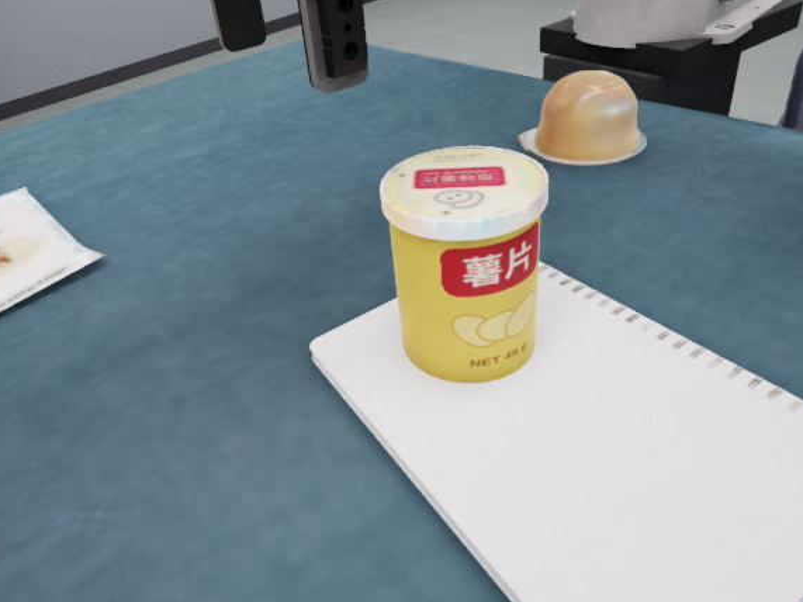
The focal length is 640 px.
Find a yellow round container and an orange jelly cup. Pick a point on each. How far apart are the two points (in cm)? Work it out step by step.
Yellow round container: at (460, 318), depth ≈ 27.3 cm
Orange jelly cup: at (584, 107), depth ≈ 46.6 cm
Gap in the image plane ≈ 18.5 cm
Depth gap = 46.6 - 27.3 = 19.3 cm
Total distance = sqrt(gap in the image plane^2 + depth gap^2) = sqrt(18.5^2 + 19.3^2) = 26.7 cm
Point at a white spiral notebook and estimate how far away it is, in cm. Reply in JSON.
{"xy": [620, 528], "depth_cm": 22.4}
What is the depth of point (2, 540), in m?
0.27
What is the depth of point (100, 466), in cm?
29.2
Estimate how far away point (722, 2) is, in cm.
61.9
